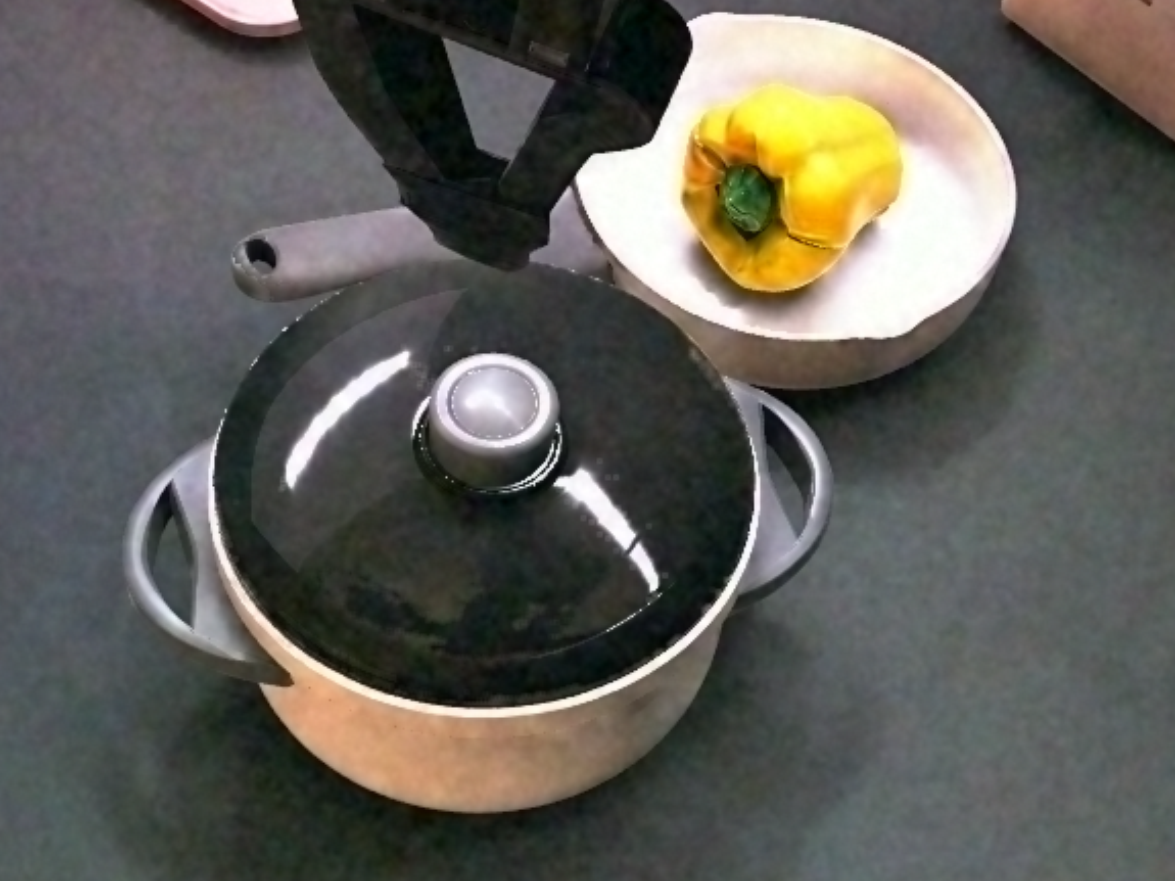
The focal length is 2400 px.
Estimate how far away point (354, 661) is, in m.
0.472
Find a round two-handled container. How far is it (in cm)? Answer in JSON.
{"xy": [485, 749], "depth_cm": 48.9}
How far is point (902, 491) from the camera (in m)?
0.592
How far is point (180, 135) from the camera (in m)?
0.641
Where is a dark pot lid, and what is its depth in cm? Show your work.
Position in the image: (577, 495)
Edge pixels: (212, 468), (753, 500)
Size in the image = sqrt((753 - 212)^2 + (500 - 468)^2) = 542 px
Actual size ≈ 11.2 cm
Distance = focal length * actual size / size in the image = 2400 * 11.2 / 542 = 49.6 cm
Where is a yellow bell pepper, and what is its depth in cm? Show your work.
Position in the image: (787, 203)
Edge pixels: (709, 249), (855, 102)
Size in the image = sqrt((855 - 709)^2 + (249 - 102)^2) = 207 px
Actual size ≈ 5.5 cm
Distance = focal length * actual size / size in the image = 2400 * 5.5 / 207 = 63.8 cm
